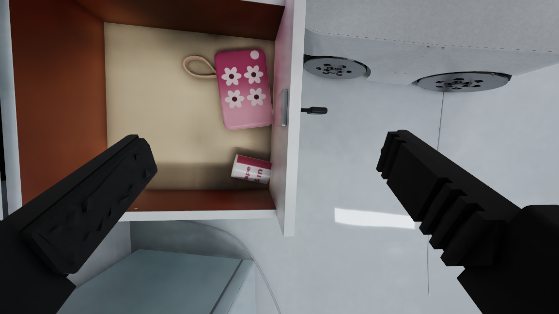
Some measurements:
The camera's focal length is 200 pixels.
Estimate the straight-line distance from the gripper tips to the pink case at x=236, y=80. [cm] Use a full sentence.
The gap from the gripper tips to the pink case at x=236, y=80 is around 28.7 cm.
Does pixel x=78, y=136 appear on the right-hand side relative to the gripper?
No
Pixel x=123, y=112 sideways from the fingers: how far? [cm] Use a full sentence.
To line the gripper up with pixel x=123, y=112, it needs to move 25.1 cm left.
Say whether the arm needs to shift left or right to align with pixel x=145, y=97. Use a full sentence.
Horizontally, pixel x=145, y=97 is offset from the gripper to the left.
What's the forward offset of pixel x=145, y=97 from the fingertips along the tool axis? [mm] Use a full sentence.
Along the tool axis, pixel x=145, y=97 sits beyond the tool tip by 274 mm.
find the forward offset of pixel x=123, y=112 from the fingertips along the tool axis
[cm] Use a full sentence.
In the gripper's forward direction, the gap from the tips to pixel x=123, y=112 measures 25.9 cm.
